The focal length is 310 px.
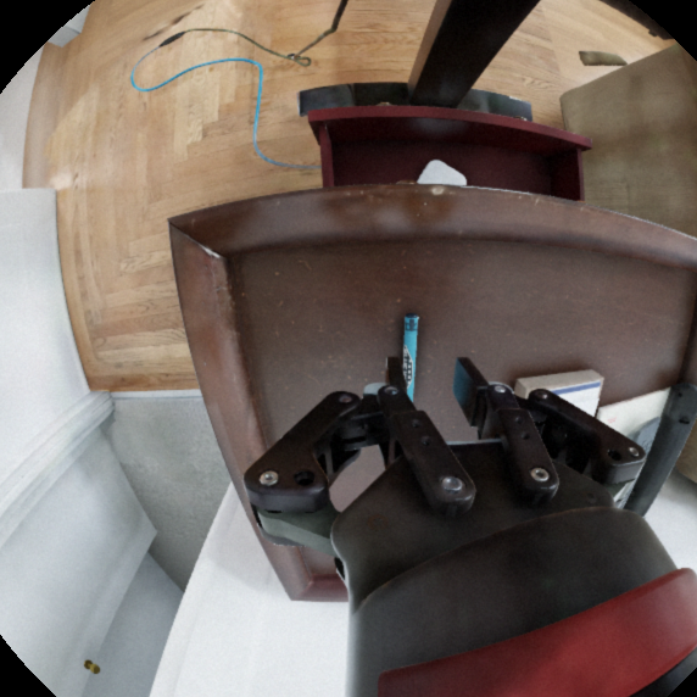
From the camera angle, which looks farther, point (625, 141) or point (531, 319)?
point (625, 141)

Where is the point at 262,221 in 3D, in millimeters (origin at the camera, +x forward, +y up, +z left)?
(162, 72, 49)

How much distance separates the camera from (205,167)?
0.742 m

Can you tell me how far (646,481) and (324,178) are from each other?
53.2 centimetres

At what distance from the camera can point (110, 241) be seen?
2.660 feet

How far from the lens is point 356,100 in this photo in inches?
22.57

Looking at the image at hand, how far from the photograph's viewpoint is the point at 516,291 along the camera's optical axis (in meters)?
0.193

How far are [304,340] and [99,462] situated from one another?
1.422 m

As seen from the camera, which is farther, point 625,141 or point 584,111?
point 584,111

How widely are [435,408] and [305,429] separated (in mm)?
153

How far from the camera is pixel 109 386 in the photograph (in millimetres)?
1001

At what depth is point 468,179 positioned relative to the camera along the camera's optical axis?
14.91 inches

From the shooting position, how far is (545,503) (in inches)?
2.51

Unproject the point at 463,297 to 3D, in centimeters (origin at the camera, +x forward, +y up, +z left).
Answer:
(19.7, 3.4, -7.7)

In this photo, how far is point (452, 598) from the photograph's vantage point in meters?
0.030

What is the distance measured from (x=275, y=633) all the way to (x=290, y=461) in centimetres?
39.4

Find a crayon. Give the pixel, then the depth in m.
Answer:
(411, 347), 0.201 m

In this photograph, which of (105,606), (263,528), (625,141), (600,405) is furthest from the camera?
(105,606)
